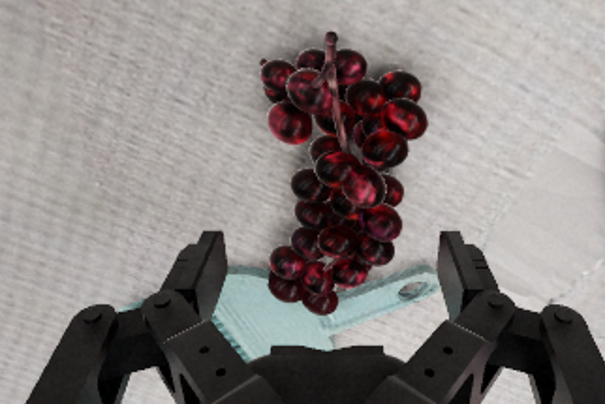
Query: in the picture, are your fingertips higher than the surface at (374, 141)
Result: no
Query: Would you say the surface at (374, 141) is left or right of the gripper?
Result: right
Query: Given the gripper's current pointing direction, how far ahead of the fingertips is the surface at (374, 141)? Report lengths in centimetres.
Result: 2.4cm
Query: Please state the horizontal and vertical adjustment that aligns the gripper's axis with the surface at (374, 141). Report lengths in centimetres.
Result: right by 1.8cm, then up by 3.4cm
